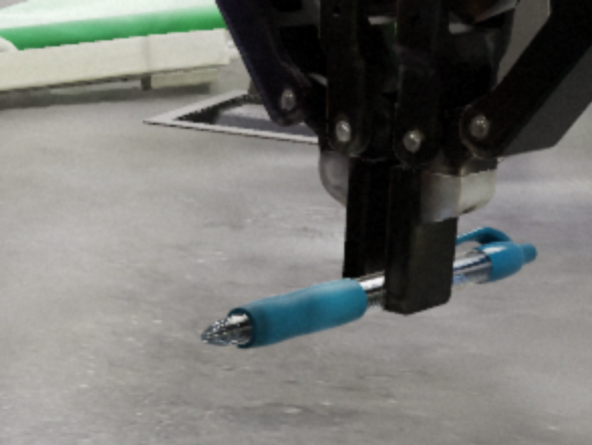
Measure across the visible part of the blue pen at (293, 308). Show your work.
True size: about 1.1 cm
Edge pixels: (289, 292), (300, 336)
Size in pixels = sqrt((300 - 289)^2 + (336 - 292)^2) = 45 px
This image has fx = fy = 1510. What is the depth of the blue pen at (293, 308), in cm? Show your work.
Distance = focal length * true size / size in pixels = 1510 * 1.1 / 45 = 36.9 cm
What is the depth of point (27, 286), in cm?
62.7
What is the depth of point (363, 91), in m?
0.372
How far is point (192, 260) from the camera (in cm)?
66.7
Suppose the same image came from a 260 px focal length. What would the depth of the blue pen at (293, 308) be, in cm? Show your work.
Distance = focal length * true size / size in pixels = 260 * 1.1 / 45 = 6.4 cm
